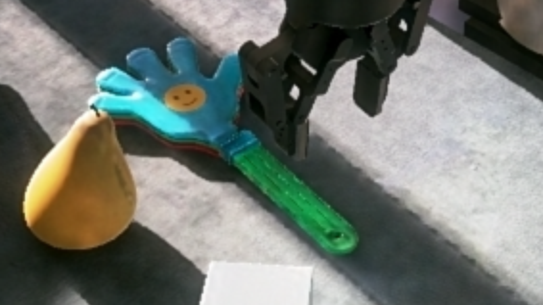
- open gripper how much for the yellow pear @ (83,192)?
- Probably around 0.072m.
